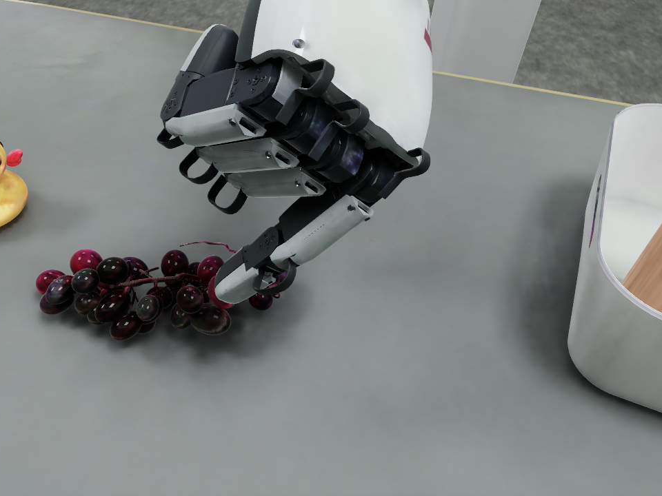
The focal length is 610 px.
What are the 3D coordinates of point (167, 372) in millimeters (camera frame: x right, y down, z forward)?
(-102, 78, 374)

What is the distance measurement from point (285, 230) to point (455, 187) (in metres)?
0.278

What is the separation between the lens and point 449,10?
3.204ft

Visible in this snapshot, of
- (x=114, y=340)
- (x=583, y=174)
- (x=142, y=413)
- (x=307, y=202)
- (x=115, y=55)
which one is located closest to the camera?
(x=307, y=202)

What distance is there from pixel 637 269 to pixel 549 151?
182 mm

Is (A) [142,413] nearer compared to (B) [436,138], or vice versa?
(A) [142,413]

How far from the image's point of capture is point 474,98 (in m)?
0.620

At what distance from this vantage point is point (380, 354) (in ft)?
1.307

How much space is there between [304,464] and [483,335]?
0.153 meters

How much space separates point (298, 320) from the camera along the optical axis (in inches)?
16.17

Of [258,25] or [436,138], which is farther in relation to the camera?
[436,138]

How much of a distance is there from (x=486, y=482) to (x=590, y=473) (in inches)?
2.42

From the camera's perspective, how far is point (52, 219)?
17.91 inches

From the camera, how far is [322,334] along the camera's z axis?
1.328ft

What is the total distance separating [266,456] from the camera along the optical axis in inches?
13.51

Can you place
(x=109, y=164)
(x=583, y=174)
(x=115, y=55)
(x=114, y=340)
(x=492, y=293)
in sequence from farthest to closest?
1. (x=115, y=55)
2. (x=583, y=174)
3. (x=109, y=164)
4. (x=492, y=293)
5. (x=114, y=340)

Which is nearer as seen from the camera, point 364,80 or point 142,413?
point 364,80

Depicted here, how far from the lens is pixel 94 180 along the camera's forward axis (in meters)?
0.490

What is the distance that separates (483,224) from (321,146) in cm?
29.6

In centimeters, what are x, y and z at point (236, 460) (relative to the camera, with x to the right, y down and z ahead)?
(-5.3, 12.0, 34.0)

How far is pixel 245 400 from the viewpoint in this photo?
366 mm

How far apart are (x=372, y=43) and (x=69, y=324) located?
277 mm

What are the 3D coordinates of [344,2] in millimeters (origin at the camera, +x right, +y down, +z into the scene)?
(5, -91, 226)
